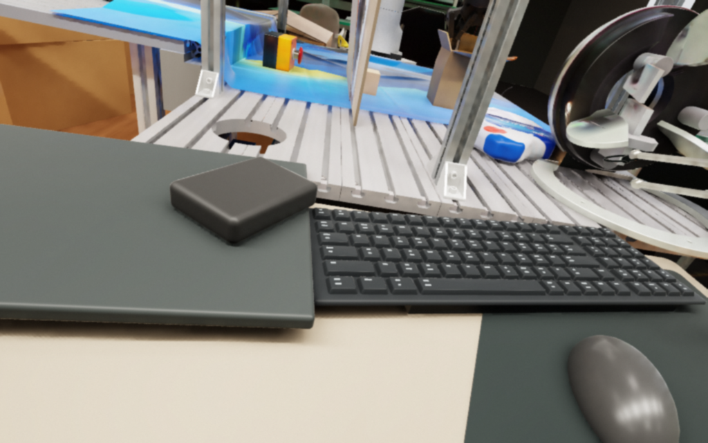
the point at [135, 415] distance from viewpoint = 18 cm
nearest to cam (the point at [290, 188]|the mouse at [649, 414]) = the mouse at [649, 414]
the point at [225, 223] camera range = 26 cm
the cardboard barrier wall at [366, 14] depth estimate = 64 cm
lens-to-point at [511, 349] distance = 27 cm
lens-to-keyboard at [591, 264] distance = 36 cm
